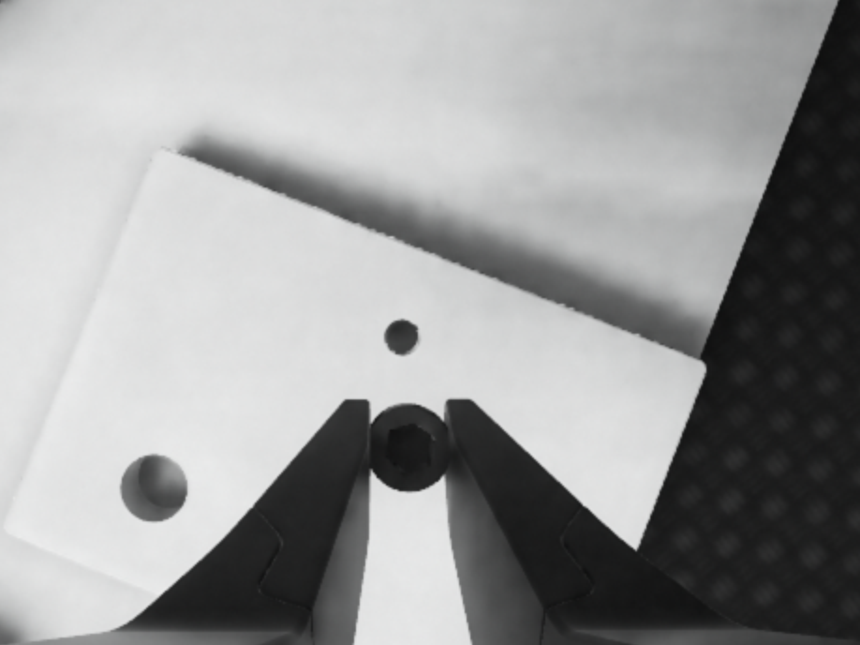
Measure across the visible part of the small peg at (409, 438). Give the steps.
True span ≈ 1.3 cm
Opposite edges: (409, 403), (409, 493)
Span in pixels = 493 - 403 = 90 px
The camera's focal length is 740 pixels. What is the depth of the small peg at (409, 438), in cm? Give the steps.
Distance from the camera = focal length * true span / span in pixels = 740 * 1.3 / 90 = 10.7 cm
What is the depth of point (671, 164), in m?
0.202
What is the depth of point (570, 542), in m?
0.078
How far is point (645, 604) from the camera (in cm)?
6.8
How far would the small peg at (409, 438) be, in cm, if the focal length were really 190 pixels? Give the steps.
Distance from the camera = focal length * true span / span in pixels = 190 * 1.3 / 90 = 2.7 cm
